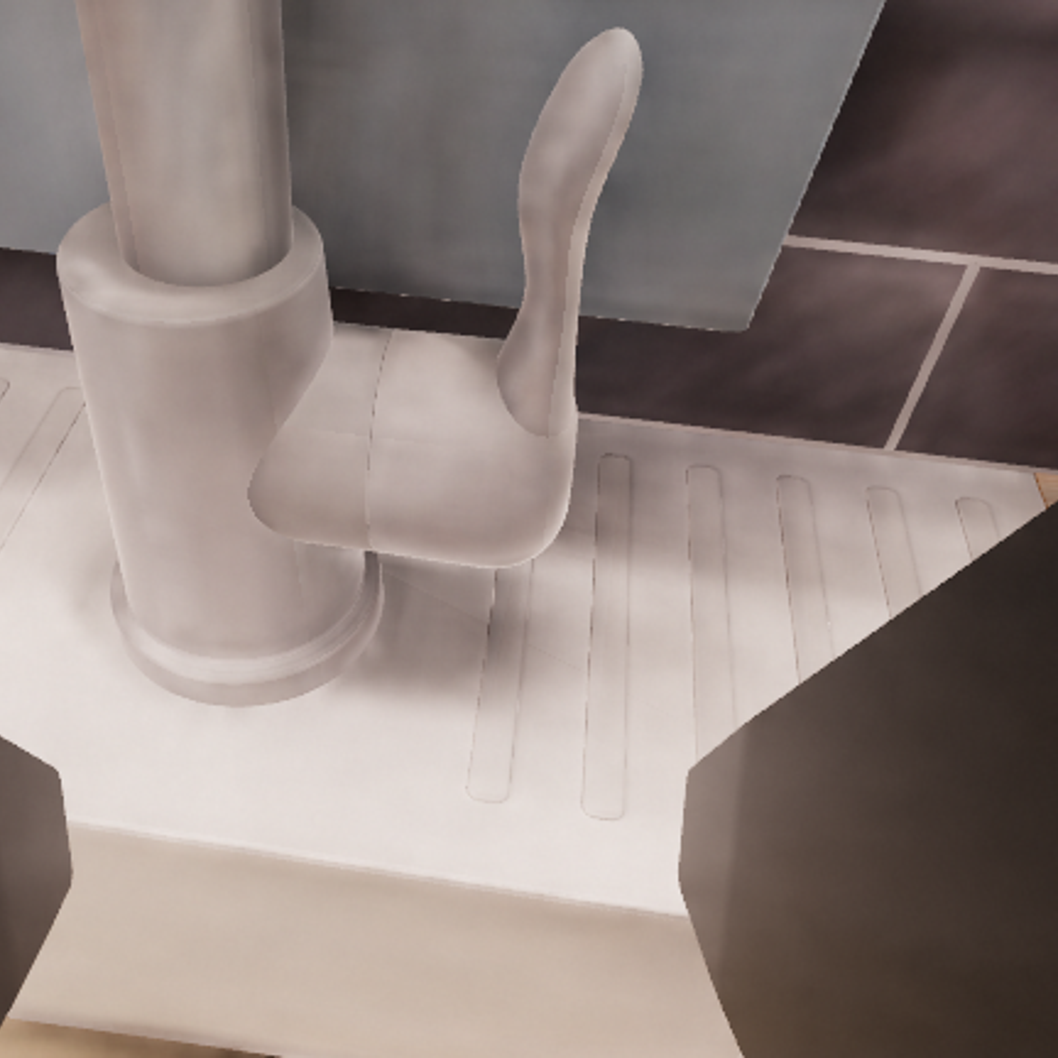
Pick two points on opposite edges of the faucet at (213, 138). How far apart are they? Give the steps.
Real size ~ 2.3 cm
Opposite edges: (100, 145), (288, 135)
Size in the image = sqrt((288 - 100)**2 + (145 - 135)**2) = 188 px
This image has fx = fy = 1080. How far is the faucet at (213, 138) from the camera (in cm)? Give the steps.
Depth = focal length * real size / size in the image = 1080 * 2.3 / 188 = 13.2 cm
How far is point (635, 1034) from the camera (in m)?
0.20
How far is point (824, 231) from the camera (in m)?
0.20
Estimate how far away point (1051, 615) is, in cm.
4.2
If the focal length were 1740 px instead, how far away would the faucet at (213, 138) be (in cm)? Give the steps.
Depth = focal length * real size / size in the image = 1740 * 2.3 / 188 = 21.3 cm
